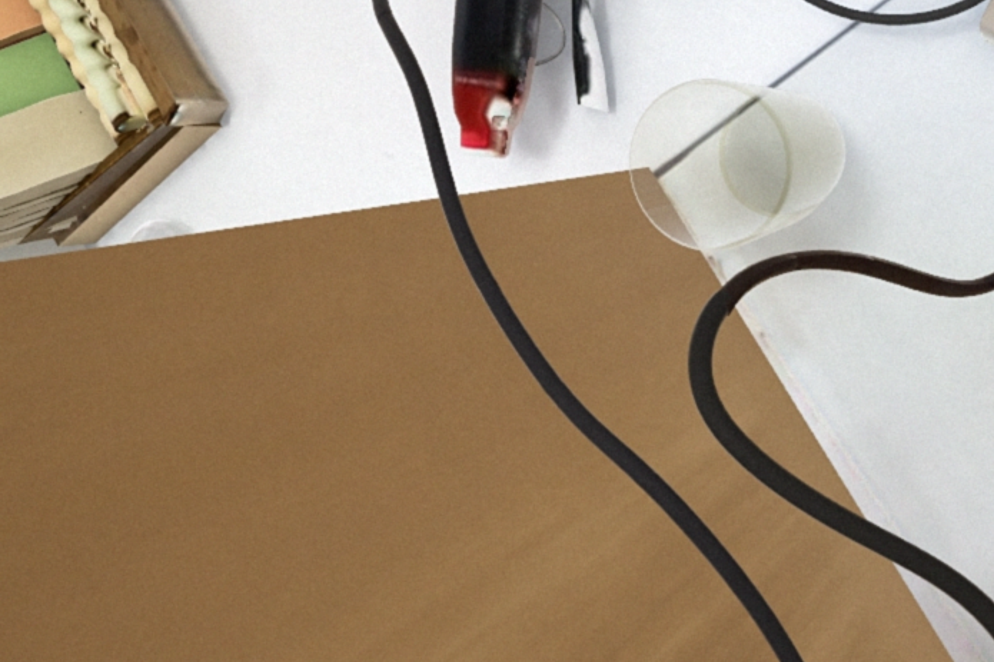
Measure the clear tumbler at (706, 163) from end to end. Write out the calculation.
Real span ≈ 10.0 cm
Edges: (629, 151), (836, 185)
Span in pixels = √((836 − 629)² + (185 − 151)²) = 210 px
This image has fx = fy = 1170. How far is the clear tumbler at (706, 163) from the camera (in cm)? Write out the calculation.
Depth = focal length × real span ÷ span in pixels = 1170 × 10.0 ÷ 210 = 55.7 cm
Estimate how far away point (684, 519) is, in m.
0.333
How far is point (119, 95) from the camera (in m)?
0.714
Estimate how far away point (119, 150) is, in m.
0.731
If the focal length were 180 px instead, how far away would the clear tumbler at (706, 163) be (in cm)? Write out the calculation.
Depth = focal length × real span ÷ span in pixels = 180 × 10.0 ÷ 210 = 8.6 cm
